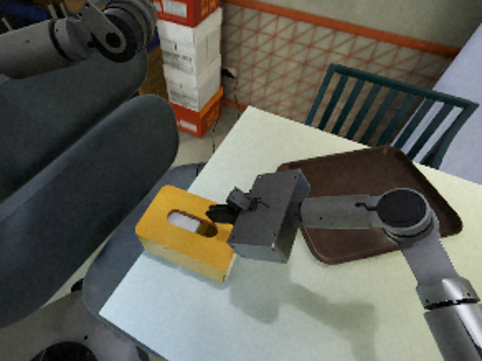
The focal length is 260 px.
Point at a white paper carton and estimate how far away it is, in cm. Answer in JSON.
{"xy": [185, 40], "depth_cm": 131.6}
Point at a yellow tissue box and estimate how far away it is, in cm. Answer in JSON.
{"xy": [218, 277], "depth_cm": 54.3}
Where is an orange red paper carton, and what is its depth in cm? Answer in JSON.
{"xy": [184, 122], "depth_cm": 181.5}
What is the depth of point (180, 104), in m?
1.67
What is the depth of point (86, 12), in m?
0.32
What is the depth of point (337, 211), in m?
0.32
